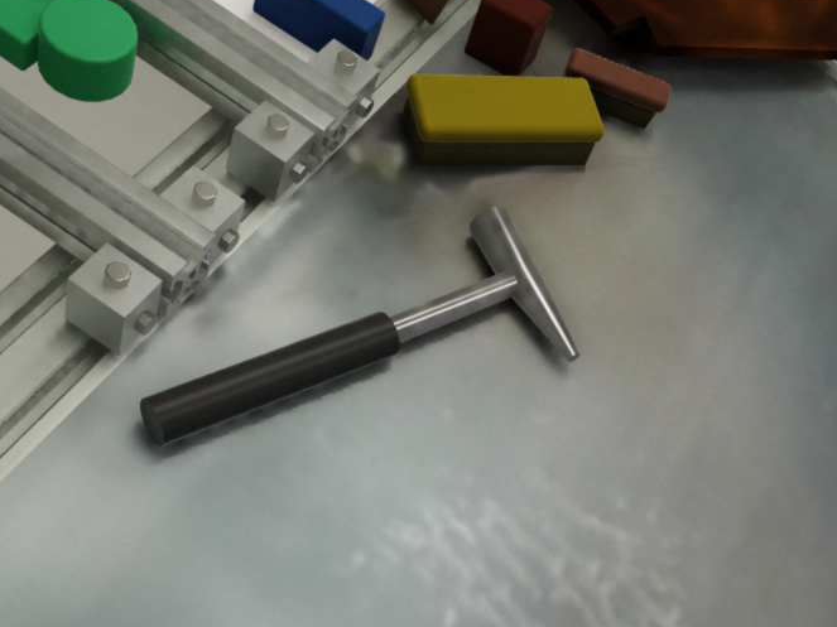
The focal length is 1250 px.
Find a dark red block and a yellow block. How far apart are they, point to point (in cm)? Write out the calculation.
Dark red block: at (491, 38), depth ≈ 64.8 cm
Yellow block: at (490, 110), depth ≈ 60.5 cm
Gap across the image ≈ 4.9 cm
Depth gap = 64.8 − 60.5 = 4.3 cm
Distance = √(gap across the image² + depth gap²) = √(4.9² + 4.3²) = 6.5 cm
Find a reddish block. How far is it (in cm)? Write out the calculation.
Pixel: (619, 81)
Edges: (564, 70), (664, 109)
Apparent size = √((664 − 564)² + (109 − 70)²) = 107 px
True size ≈ 5.6 cm
Depth = focal length × true size / apparent size = 1250 × 5.6 / 107 = 65.4 cm
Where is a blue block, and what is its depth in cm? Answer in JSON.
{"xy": [312, 23], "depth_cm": 60.6}
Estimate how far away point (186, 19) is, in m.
0.57
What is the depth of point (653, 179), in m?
0.65
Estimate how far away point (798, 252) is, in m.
0.65
